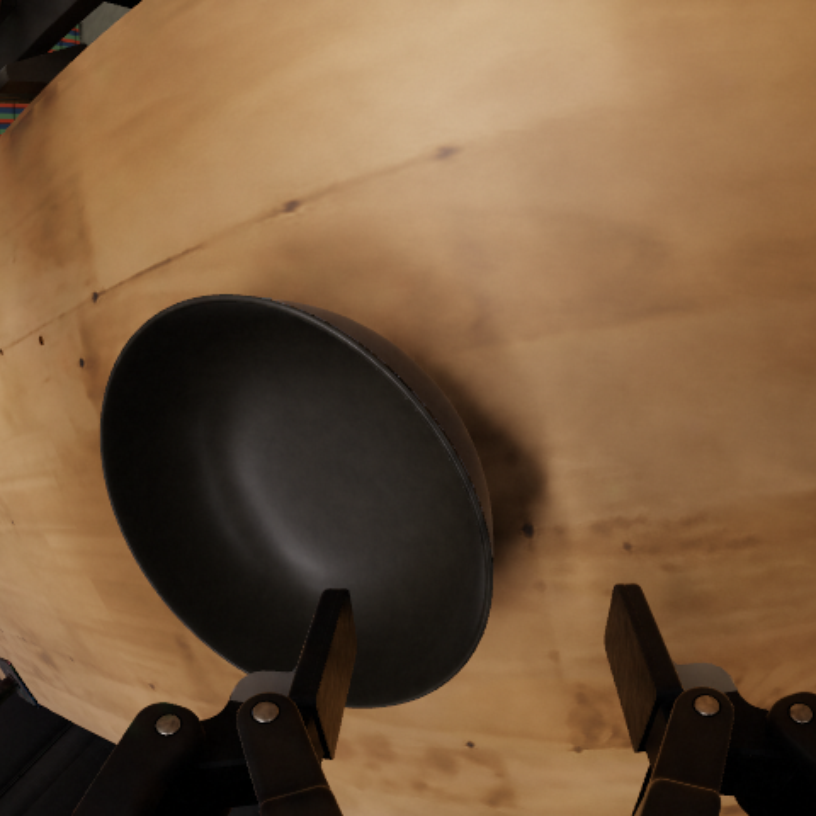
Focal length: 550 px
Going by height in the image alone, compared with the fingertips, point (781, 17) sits higher.
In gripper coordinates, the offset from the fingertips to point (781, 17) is 10.7 cm right, 17.6 cm up and 6.3 cm forward.
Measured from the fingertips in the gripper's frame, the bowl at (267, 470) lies 9.8 cm left, 1.9 cm down and 11.2 cm forward.
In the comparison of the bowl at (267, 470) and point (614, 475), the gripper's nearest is point (614, 475).
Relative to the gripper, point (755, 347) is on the right.
